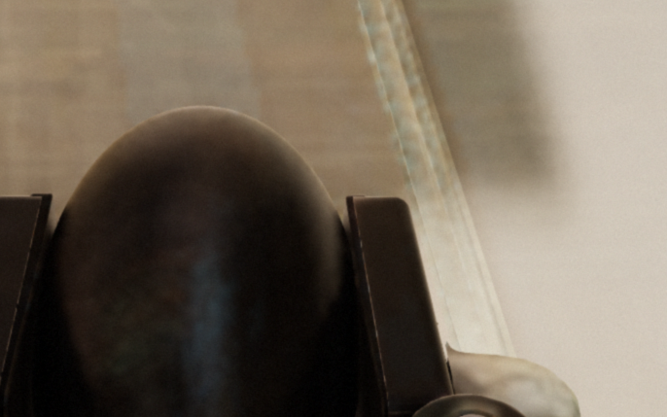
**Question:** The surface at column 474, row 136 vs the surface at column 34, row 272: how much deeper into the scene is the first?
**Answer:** 11.6 cm

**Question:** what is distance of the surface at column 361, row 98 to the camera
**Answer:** 25.4 cm

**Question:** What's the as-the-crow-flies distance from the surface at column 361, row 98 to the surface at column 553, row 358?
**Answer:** 5.4 cm

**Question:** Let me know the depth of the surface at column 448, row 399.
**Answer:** 13.1 cm

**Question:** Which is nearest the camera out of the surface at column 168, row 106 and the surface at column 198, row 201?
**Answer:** the surface at column 198, row 201

